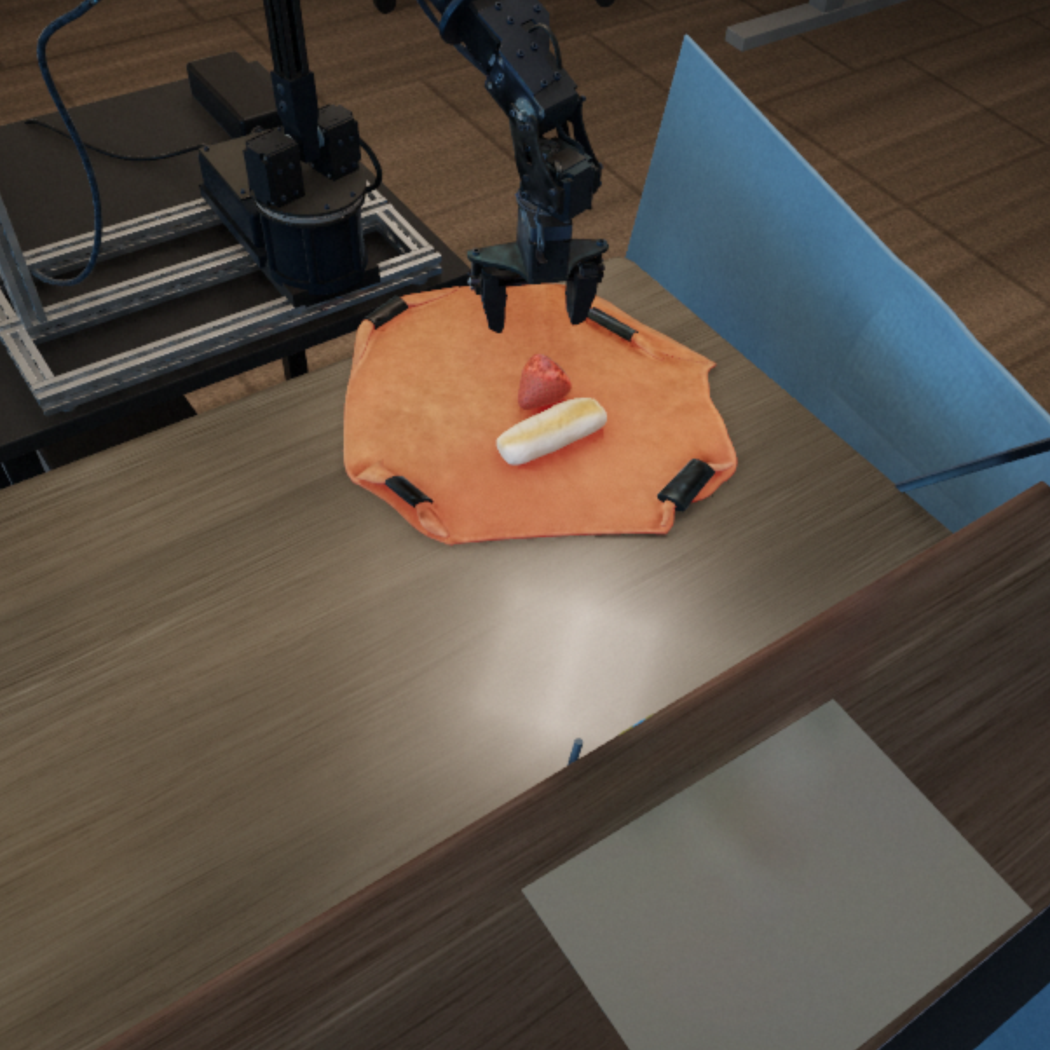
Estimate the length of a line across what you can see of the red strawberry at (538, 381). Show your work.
True span ~ 4.1 cm
Edges: (519, 381), (571, 381)
Apparent span = 571 - 519 = 52 px
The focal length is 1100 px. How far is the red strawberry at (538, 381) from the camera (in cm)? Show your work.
Depth = focal length * true span / apparent span = 1100 * 4.1 / 52 = 86.7 cm
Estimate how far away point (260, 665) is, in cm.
72.4
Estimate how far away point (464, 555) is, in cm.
79.2
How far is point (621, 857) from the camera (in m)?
0.556
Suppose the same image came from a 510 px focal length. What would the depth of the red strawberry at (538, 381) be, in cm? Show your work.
Depth = focal length * true span / apparent span = 510 * 4.1 / 52 = 40.2 cm
